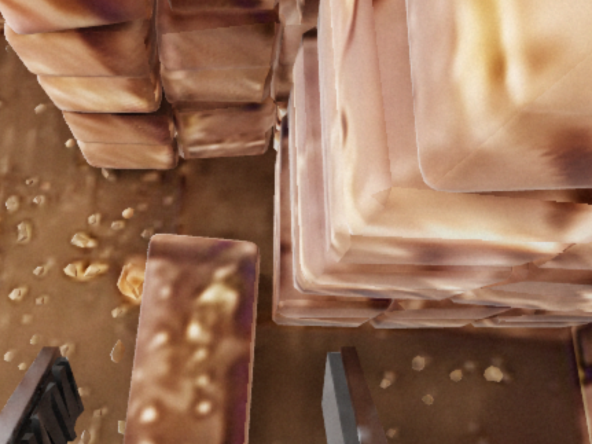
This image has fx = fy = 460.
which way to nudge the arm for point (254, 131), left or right right
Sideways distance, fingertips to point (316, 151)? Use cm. right: 2.6 cm
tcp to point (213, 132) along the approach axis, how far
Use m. ~0.057 m
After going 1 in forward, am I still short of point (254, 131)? yes
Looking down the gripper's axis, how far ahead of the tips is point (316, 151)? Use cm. ~0.5 cm
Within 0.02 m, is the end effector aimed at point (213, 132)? no
